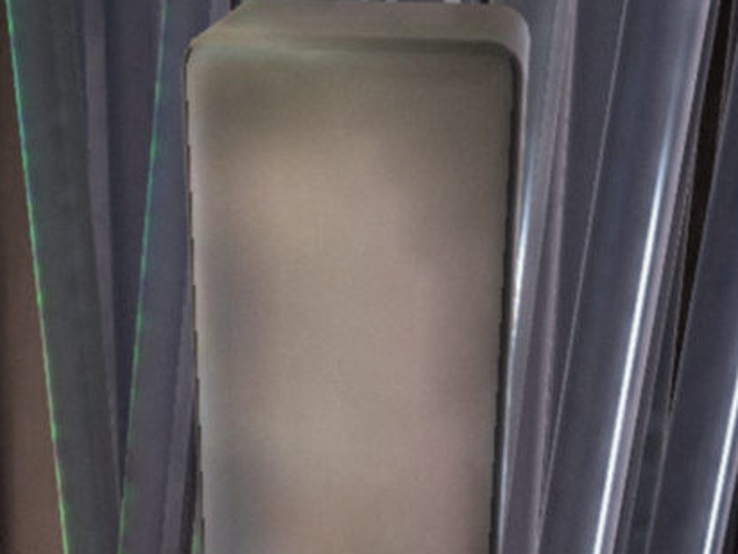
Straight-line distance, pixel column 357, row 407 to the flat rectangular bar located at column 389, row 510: 1.0 centimeters.
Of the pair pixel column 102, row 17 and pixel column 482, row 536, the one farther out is pixel column 102, row 17.
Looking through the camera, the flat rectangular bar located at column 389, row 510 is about 11.4 centimeters away.
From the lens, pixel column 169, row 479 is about 23.5 centimeters away.
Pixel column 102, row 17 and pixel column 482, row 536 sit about 13.8 centimeters from each other.
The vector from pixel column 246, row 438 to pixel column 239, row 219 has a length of 2.0 centimeters.
